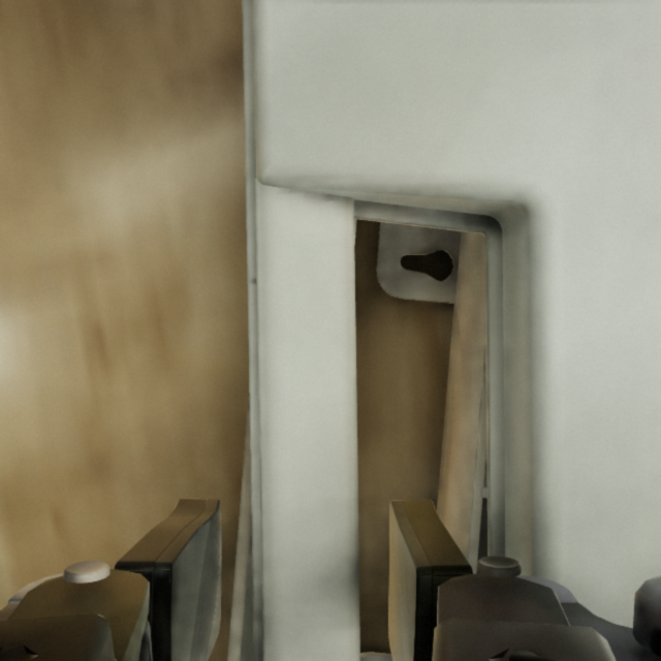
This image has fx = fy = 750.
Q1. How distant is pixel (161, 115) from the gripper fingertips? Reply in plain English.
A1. Measured from the fingertips, pixel (161, 115) is 0.104 m away.

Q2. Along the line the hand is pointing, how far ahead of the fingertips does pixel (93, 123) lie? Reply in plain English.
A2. Moving straight along its axis, the tool tip reaches the level of pixel (93, 123) after 0.049 m.

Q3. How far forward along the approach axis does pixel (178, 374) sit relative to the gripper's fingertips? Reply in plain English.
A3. The gripper's remaining advance to be level with pixel (178, 374) is 0.049 m.

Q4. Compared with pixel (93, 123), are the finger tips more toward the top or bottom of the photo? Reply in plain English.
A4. The finger tips are closer to the bottom edge than pixel (93, 123).

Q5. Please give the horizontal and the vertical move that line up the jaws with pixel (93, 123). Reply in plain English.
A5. To center pixel (93, 123) on the tool axis, the gripper moves 0.050 m to the left and 0.083 m up.

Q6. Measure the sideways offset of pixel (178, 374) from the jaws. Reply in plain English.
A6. The arm's lateral step to align the jaws with pixel (178, 374) is 0.031 m to the left.

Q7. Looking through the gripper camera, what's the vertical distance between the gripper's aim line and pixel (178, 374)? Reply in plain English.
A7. Aligning the fingers with pixel (178, 374), as seen in the wrist camera, takes a vertical move of 0.027 m up.

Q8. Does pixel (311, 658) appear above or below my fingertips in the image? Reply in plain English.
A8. In the image, pixel (311, 658) is below the fingertips.

